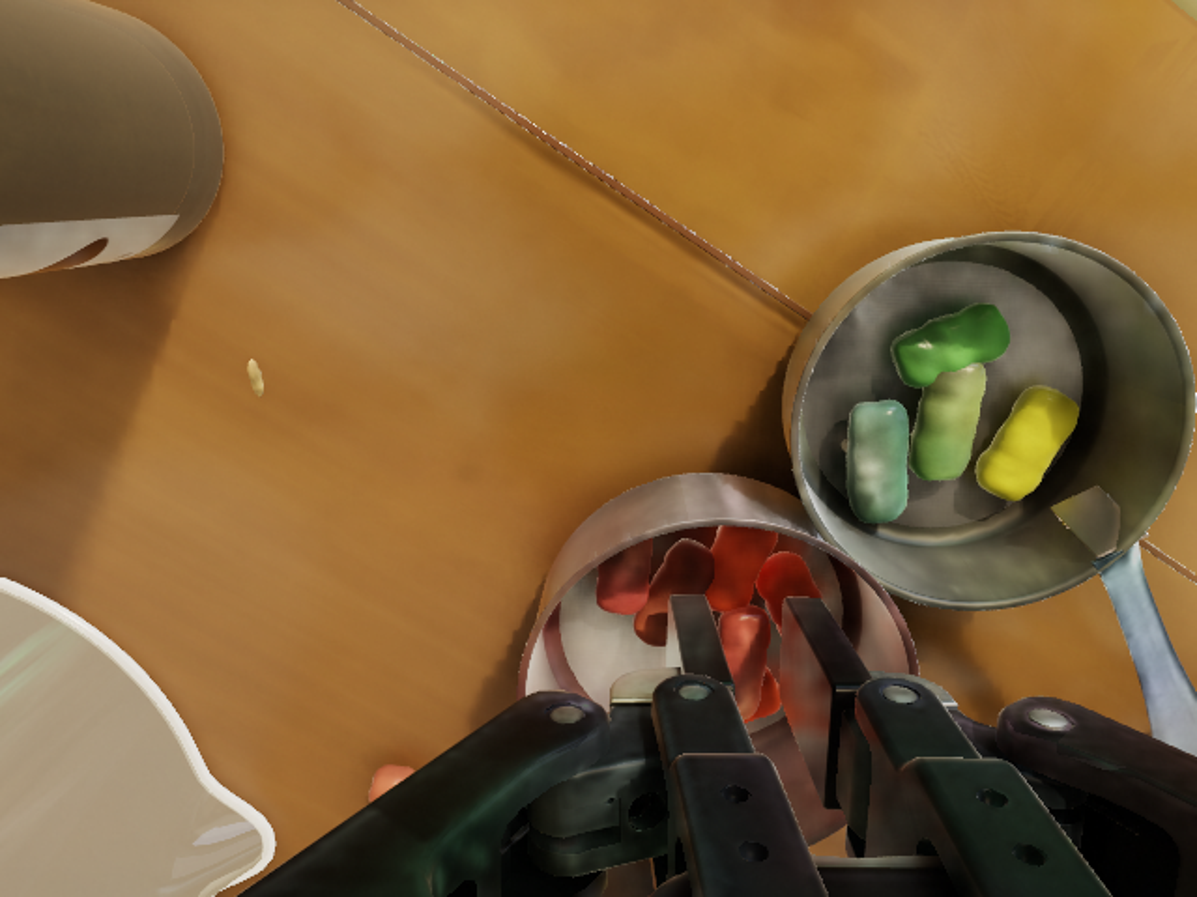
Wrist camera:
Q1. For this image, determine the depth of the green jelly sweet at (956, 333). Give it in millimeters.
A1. ~155 mm

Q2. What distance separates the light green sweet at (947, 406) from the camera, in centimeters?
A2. ~15.9 cm

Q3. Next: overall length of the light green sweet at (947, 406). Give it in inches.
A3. ~0.8 in

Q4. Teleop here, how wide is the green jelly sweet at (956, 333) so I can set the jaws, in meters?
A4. ~0.010 m

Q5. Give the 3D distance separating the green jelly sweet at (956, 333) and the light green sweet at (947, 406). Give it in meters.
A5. ~0.014 m

